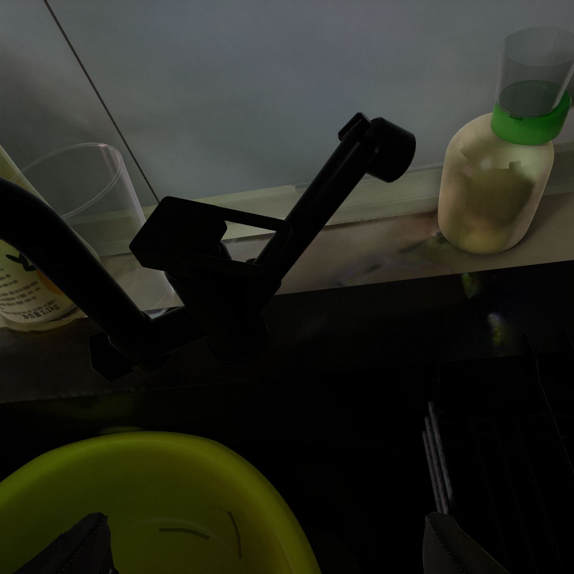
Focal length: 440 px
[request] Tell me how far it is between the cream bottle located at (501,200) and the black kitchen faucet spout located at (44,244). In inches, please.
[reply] 10.9 inches
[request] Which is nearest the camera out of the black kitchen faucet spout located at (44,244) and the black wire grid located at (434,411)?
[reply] the black kitchen faucet spout
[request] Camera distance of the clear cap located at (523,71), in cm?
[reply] 24.4 centimeters
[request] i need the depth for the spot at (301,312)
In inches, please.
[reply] 13.8 inches
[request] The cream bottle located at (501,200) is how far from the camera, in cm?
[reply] 29.9 centimeters
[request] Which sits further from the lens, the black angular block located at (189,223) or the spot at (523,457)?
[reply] the spot at (523,457)
